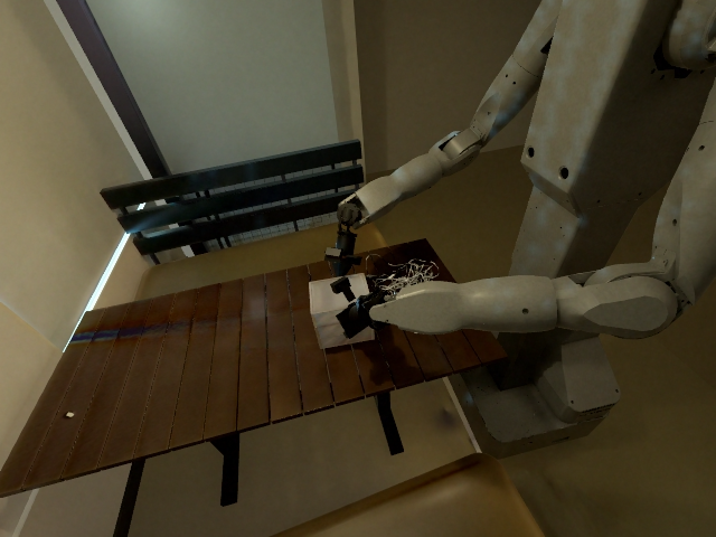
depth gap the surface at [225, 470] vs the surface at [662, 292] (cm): 91.3
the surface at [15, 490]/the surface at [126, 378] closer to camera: surface at [15, 490]
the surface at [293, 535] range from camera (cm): 91.7
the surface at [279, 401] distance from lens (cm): 86.7
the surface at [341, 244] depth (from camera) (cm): 95.5
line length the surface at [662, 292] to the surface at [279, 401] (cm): 84.1
